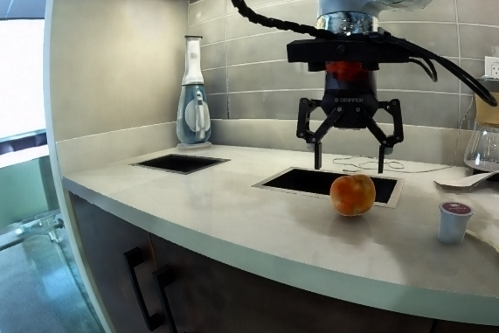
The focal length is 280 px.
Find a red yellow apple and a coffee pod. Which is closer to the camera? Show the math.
Red yellow apple: at (360, 197), depth ≈ 37.8 cm
Coffee pod: at (452, 211), depth ≈ 30.0 cm
Comparison: 30.0 < 37.8
Closer to the camera: coffee pod
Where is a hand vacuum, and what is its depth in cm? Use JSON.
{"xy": [196, 111], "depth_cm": 96.6}
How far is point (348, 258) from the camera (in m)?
0.304
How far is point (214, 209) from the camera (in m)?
0.458
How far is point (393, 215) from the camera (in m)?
0.410
